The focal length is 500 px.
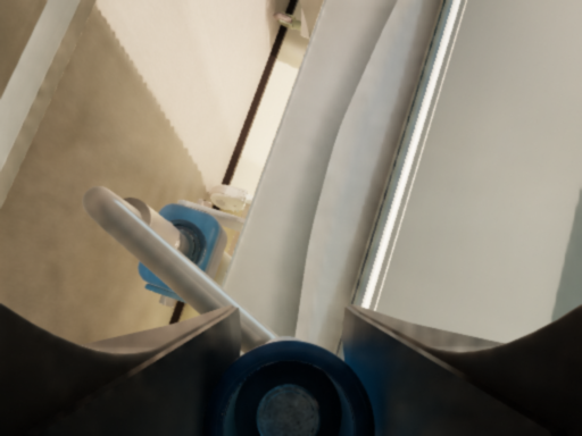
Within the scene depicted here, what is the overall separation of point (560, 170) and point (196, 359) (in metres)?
0.267

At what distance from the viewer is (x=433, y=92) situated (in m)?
0.283

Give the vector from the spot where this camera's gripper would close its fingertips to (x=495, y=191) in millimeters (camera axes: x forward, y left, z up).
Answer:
(154, -113, 40)

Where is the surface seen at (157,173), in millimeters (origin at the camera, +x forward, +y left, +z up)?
(1452, 387, 130)

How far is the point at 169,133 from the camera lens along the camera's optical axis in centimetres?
144.8

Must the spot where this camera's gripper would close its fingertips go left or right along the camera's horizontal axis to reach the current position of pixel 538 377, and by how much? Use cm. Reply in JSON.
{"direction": "right", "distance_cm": 1.8}

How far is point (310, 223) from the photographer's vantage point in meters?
0.323

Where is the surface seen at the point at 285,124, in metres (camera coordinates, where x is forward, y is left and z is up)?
(0.337, 0.003, 0.063)

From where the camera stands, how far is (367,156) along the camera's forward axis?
0.297 meters

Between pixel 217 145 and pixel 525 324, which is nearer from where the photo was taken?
pixel 525 324

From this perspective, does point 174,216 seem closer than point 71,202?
Yes

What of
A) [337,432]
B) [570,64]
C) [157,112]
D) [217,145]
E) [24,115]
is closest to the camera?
[337,432]

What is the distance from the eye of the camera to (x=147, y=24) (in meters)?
1.097

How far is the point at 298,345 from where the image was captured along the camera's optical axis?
3.14 inches

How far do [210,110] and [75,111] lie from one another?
870mm

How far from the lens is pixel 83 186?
105.1cm

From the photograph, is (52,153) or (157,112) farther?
(157,112)

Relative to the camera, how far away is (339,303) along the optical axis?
27.7 cm

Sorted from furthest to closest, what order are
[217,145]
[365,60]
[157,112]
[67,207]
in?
[217,145], [157,112], [67,207], [365,60]

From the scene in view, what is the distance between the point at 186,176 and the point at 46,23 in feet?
4.120

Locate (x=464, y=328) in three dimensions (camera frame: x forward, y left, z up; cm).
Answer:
(26.1, -9.0, -5.8)

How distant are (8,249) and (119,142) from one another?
379mm

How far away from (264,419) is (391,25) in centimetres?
28.9

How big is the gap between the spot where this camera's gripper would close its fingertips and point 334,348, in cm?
15.7

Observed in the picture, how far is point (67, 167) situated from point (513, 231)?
0.893 m

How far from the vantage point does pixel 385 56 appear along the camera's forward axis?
12.31 inches

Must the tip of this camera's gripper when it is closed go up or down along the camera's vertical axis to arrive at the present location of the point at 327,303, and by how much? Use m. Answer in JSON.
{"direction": "down", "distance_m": 0.023}
